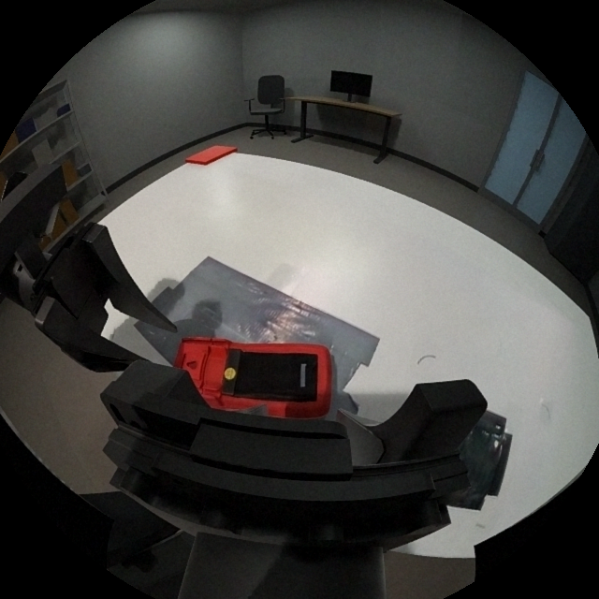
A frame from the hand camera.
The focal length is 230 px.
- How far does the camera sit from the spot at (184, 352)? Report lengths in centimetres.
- The camera is 21.8 centimetres from the spot at (184, 352).
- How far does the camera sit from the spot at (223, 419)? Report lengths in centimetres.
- The camera is 3.8 centimetres from the spot at (223, 419).
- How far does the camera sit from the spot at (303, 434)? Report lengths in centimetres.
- The camera is 3.7 centimetres from the spot at (303, 434).
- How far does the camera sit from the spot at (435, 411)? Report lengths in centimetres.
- The camera is 4.1 centimetres from the spot at (435, 411).
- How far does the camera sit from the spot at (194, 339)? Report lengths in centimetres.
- The camera is 22.4 centimetres from the spot at (194, 339).
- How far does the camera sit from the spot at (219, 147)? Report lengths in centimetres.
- The camera is 69.5 centimetres from the spot at (219, 147).
